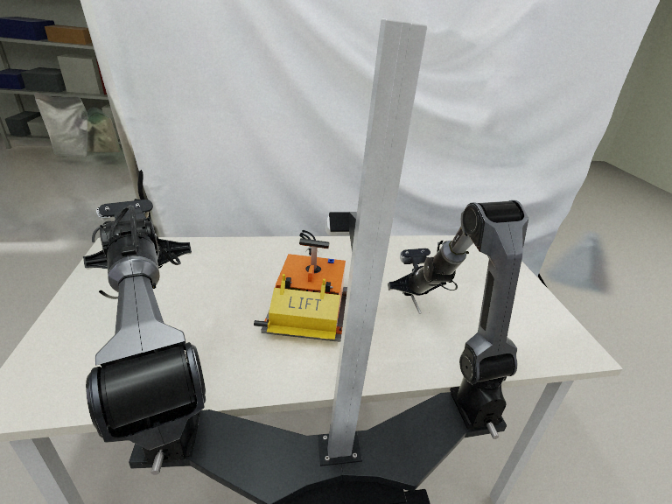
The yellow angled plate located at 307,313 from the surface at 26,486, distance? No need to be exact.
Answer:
1.22 m
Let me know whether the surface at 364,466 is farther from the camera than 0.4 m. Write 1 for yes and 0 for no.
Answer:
1
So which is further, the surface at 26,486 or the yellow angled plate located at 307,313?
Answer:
the surface at 26,486
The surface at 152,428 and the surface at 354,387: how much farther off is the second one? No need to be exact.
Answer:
0.18 m
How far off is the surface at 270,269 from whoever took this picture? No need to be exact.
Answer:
1.23 m
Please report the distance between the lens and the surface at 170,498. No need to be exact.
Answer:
1.36 m
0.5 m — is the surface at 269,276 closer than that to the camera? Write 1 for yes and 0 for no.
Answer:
0
